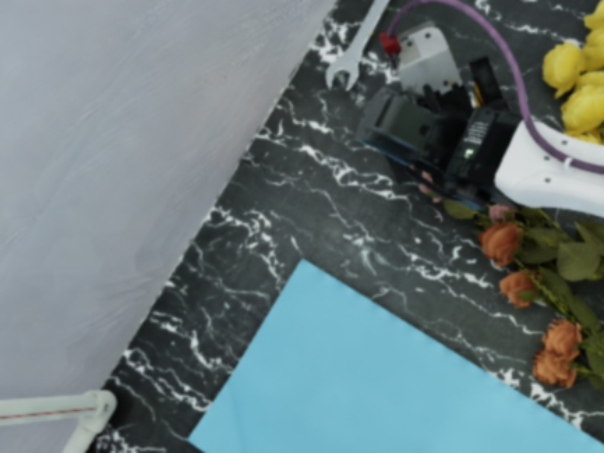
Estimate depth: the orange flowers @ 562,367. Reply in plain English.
84.0 cm.

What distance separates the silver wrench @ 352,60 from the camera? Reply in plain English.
Estimated at 100.9 cm.

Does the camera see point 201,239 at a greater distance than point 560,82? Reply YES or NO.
YES

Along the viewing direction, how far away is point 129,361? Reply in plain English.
It's roughly 102.9 cm from the lens.

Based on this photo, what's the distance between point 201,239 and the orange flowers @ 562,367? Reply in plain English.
Estimated: 47.3 cm.

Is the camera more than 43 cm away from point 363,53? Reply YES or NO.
YES

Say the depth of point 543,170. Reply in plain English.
Roughly 62.3 cm from the viewpoint.

